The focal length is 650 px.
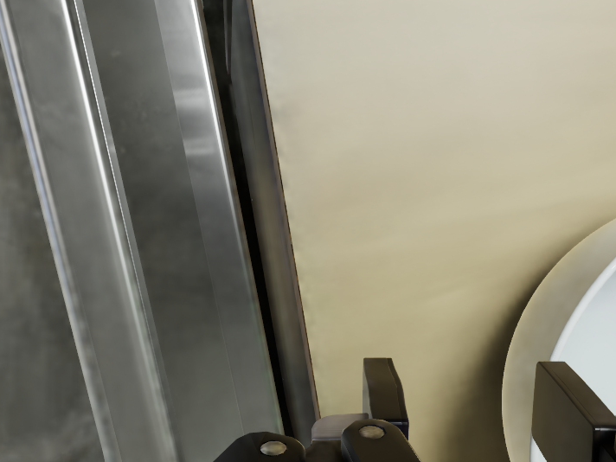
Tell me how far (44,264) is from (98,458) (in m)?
0.122

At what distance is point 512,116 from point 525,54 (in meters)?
0.025

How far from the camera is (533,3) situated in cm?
26.0

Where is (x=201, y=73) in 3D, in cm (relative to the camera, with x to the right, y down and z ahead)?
(-4.1, -5.9, 25.2)

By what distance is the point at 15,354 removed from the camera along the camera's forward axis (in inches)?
15.64

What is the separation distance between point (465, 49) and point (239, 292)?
0.131 meters

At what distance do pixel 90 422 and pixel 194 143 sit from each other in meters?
0.231

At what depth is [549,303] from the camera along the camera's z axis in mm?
226

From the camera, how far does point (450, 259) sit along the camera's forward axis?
0.267 m

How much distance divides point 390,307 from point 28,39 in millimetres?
170

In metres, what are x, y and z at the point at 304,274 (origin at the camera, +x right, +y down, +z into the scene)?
(-0.002, 0.018, 0.260)

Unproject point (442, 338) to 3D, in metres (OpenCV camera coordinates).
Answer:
(0.057, 0.046, 0.270)

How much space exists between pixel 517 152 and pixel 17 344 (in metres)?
0.311

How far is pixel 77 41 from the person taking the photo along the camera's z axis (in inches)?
9.61

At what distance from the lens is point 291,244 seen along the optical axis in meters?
0.260

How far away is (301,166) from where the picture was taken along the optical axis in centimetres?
25.6

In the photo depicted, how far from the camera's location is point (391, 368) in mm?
154

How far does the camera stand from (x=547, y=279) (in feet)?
0.808
